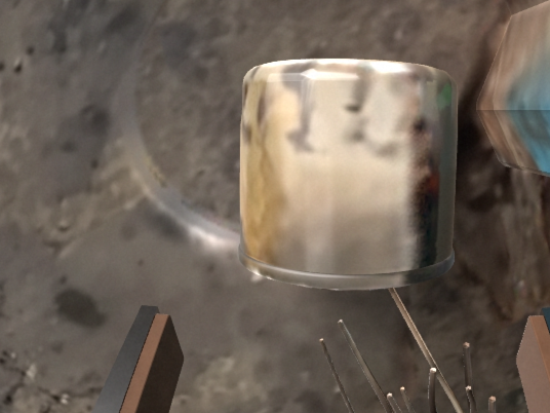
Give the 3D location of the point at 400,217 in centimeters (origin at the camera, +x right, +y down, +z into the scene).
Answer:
(3.2, 0.3, 13.6)

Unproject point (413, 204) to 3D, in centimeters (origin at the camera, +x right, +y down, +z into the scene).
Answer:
(3.5, 0.0, 13.7)

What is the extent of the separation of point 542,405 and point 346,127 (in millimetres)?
78

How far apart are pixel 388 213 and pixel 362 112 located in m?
0.026

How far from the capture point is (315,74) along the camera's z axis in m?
0.132

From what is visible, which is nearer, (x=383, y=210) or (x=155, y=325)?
(x=155, y=325)

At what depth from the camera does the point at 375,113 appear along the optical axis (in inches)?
5.16

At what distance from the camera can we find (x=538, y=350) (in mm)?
94

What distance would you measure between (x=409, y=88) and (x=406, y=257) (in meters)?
0.044

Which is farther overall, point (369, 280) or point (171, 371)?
point (369, 280)

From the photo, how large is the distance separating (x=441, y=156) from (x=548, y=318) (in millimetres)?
57

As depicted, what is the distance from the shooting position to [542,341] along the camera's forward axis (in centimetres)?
9.5

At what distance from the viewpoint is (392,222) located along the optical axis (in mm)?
136

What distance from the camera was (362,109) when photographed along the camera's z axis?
0.429 ft

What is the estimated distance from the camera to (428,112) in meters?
0.136

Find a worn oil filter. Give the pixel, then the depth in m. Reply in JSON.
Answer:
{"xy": [331, 149], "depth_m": 0.133}

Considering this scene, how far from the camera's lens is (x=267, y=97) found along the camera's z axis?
14.2cm
